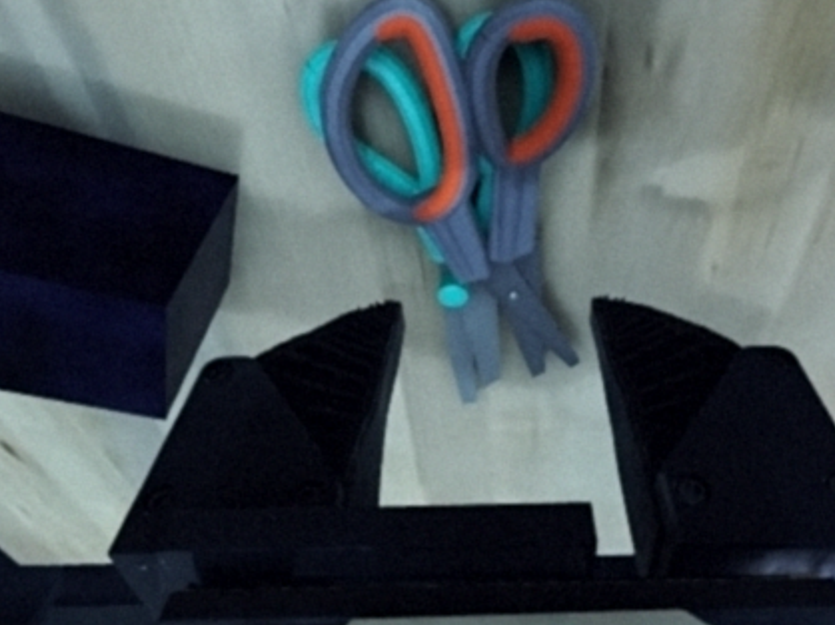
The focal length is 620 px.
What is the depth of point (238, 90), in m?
0.215
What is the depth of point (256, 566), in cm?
10.2
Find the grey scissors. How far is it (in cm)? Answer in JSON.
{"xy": [460, 234], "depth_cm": 23.3}
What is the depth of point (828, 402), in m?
0.333
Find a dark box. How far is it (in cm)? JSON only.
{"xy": [100, 222], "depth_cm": 19.9}
